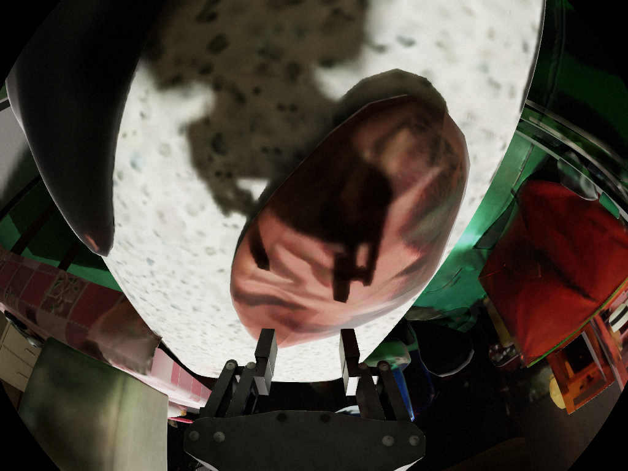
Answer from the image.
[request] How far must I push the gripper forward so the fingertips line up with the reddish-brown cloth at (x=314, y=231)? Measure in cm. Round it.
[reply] Estimated 1 cm.
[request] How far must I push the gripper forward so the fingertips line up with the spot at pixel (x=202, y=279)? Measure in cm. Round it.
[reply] Estimated 6 cm.
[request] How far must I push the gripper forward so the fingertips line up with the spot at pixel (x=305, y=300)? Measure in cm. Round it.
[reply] Estimated 4 cm.
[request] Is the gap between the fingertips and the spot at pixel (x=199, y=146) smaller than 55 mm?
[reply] no
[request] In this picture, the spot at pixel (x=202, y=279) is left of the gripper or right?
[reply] Left, judging by the image.
